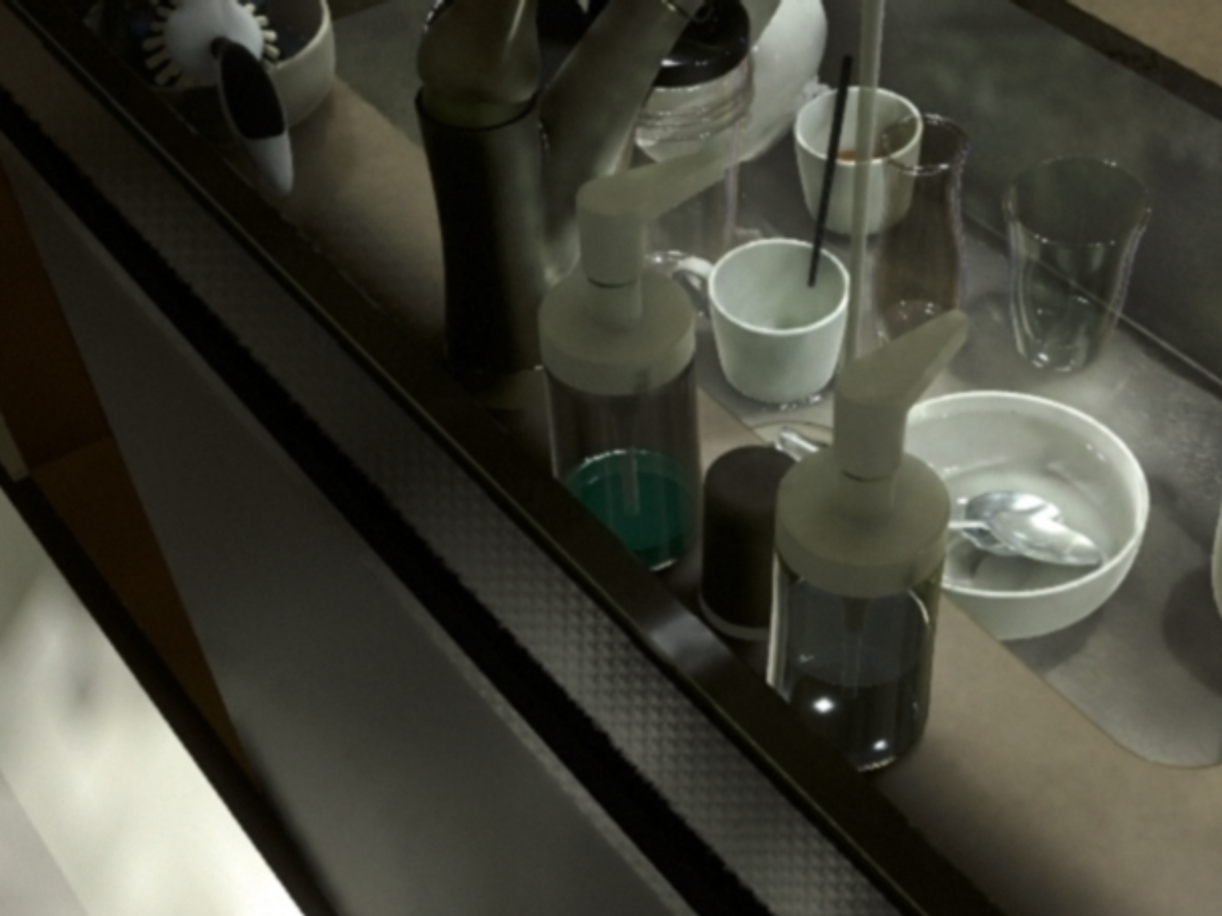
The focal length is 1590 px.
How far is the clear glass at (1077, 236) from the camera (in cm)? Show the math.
Physical span ≈ 13.1 cm
Endpoints: (1077, 157), (1077, 368)
Span in pixels = 368 - 157 = 211 px
Distance = focal length * physical span / span in pixels = 1590 * 13.1 / 211 = 98.7 cm
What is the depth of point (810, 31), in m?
1.074
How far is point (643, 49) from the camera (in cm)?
66.2
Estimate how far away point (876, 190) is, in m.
1.085
